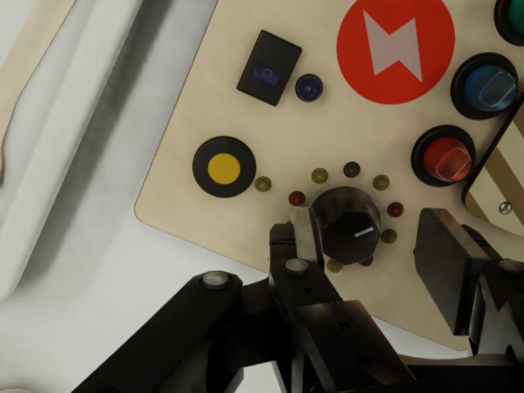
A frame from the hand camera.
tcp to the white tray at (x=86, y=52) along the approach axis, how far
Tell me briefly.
3.2 centimeters forward.
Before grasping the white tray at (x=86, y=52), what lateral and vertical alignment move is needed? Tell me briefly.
About 9.0 centimeters left and 5.3 centimeters up.
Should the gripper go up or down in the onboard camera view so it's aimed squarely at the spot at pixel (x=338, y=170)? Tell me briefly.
Up, toward the spot at pixel (x=338, y=170).
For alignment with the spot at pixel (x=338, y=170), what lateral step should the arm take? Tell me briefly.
Approximately 0.4 centimeters left.
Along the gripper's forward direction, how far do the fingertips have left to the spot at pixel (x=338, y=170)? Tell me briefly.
3.4 centimeters in the pointing direction.
